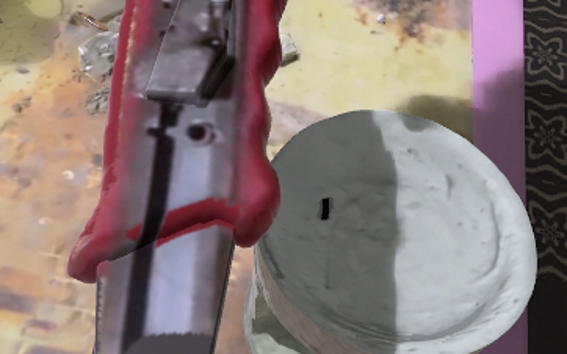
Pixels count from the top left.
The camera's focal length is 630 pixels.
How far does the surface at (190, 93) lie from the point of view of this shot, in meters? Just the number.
0.126

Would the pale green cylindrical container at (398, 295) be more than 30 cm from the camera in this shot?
no

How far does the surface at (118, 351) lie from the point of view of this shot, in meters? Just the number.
0.102

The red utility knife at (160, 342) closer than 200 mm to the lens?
yes

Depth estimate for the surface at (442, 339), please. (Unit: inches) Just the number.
6.4

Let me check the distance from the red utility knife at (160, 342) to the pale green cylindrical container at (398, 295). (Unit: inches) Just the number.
3.5

